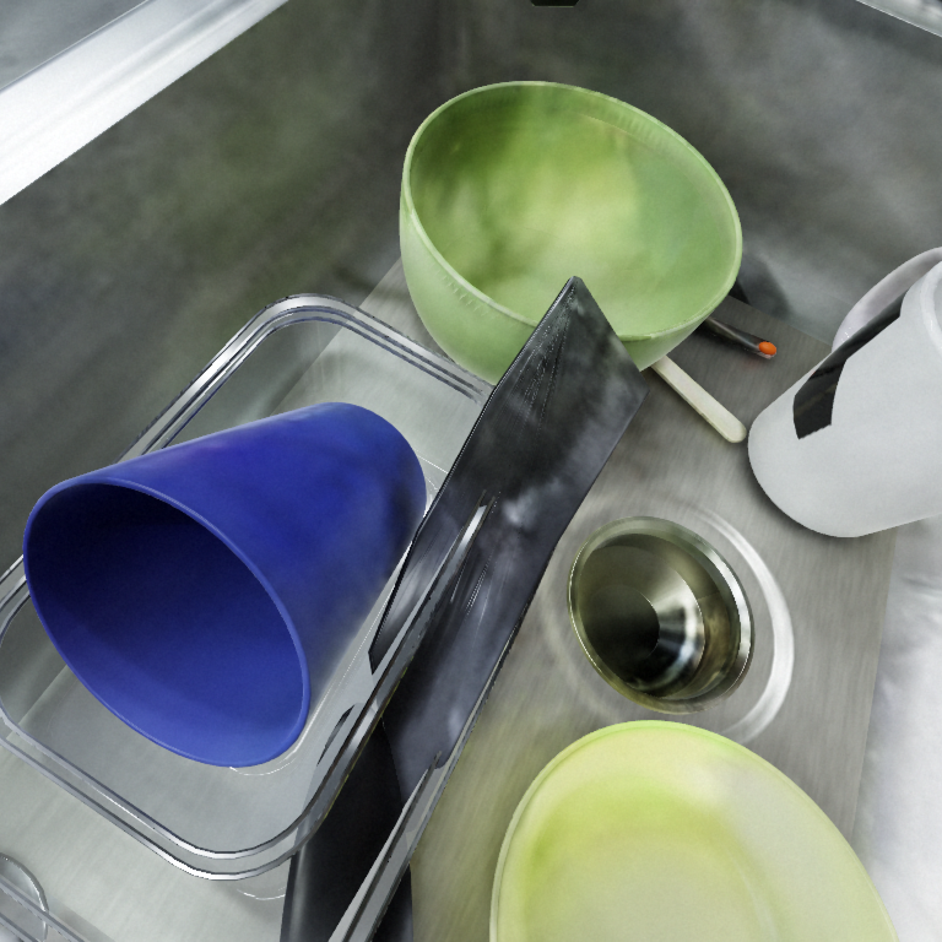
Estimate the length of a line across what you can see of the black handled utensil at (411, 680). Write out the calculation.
Physical span ~ 20.5 cm
Opposite edges: (282, 917), (608, 322)
Span in the image = sqrt((608 - 282)**2 + (917 - 322)**2) = 678 px
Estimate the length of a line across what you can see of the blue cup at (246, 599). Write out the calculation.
Physical span ~ 7.3 cm
Opposite edges: (196, 438), (292, 745)
Span in the image = sqrt((292 - 196)**2 + (745 - 438)**2) = 322 px
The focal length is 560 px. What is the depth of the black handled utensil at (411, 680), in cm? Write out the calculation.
Depth = focal length * physical span / span in the image = 560 * 20.5 / 678 = 16.9 cm
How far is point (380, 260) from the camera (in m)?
0.311
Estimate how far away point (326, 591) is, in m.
0.121
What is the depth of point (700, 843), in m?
0.207
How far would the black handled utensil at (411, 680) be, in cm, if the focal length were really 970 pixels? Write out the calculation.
Depth = focal length * physical span / span in the image = 970 * 20.5 / 678 = 29.3 cm
